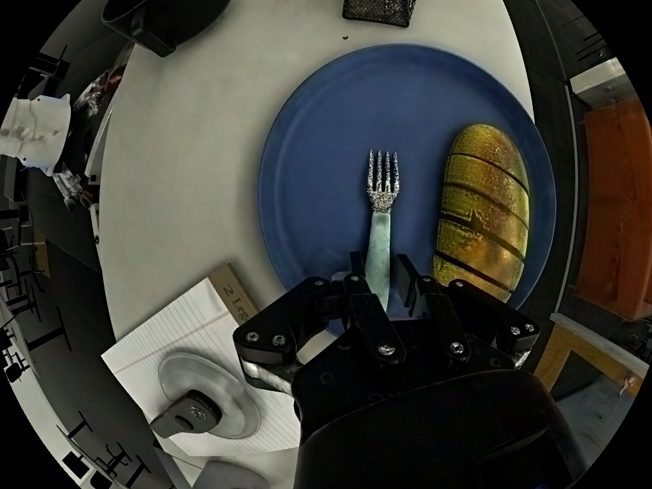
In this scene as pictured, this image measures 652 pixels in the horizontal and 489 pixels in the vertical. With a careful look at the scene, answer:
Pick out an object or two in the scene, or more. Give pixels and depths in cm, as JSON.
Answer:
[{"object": "yellow toy bread", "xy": [472, 223], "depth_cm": 13.8}, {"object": "black mesh basket", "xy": [372, 20], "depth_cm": 14.2}, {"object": "saucepan lid", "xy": [218, 403], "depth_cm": 18.3}]

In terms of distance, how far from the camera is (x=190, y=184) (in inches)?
6.93

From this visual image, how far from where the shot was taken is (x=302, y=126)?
16.1 centimetres

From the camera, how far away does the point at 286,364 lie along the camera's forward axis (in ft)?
0.248

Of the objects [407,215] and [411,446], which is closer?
[411,446]

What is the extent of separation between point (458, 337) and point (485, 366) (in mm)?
16

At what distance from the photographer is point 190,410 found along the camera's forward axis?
173 mm

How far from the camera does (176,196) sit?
0.178 metres

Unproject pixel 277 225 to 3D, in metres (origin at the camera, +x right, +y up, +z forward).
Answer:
(-0.035, 0.014, 0.170)

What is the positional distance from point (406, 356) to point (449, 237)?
0.104 m

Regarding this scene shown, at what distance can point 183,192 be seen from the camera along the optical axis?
17.7cm

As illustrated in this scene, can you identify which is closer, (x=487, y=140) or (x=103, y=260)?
(x=487, y=140)

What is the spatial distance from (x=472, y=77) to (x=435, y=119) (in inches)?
2.35

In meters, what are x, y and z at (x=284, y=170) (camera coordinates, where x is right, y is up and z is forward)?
(-0.030, 0.054, 0.166)

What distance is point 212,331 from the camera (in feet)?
0.612

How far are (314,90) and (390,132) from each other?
6.4cm

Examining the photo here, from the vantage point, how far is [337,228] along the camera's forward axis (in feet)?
0.559

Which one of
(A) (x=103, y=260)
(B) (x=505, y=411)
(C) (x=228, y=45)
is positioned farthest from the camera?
(A) (x=103, y=260)
